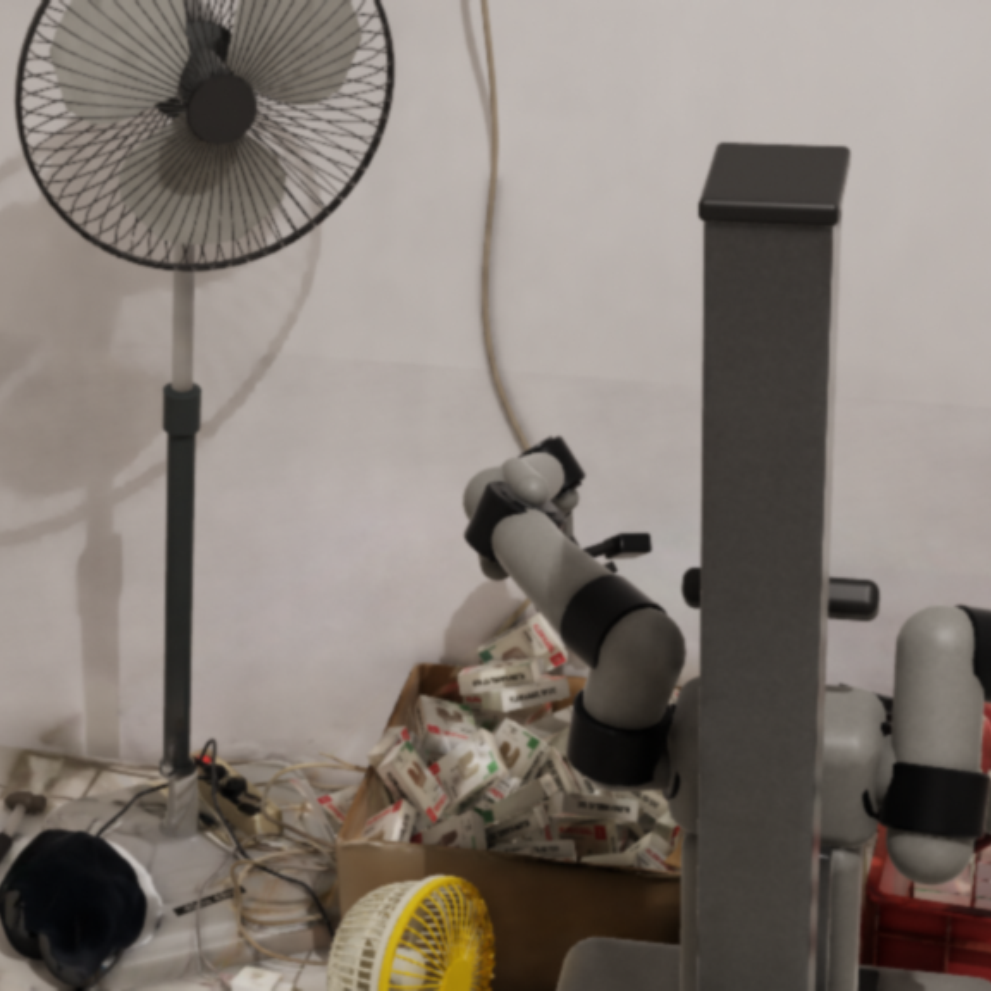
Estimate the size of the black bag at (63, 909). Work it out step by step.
Physical span ≈ 17.1 cm
Edge pixels: (20, 953), (120, 854)
Apparent span = sqrt((120 - 20)^2 + (953 - 854)^2) = 141 px
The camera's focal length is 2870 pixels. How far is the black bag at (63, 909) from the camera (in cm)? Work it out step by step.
Distance = focal length * physical span / apparent span = 2870 * 17.1 / 141 = 348.1 cm
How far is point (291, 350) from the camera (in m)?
3.473
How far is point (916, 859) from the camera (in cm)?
265.7
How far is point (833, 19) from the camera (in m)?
3.068
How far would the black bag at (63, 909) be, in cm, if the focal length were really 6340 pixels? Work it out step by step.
Distance = focal length * physical span / apparent span = 6340 * 17.1 / 141 = 768.9 cm
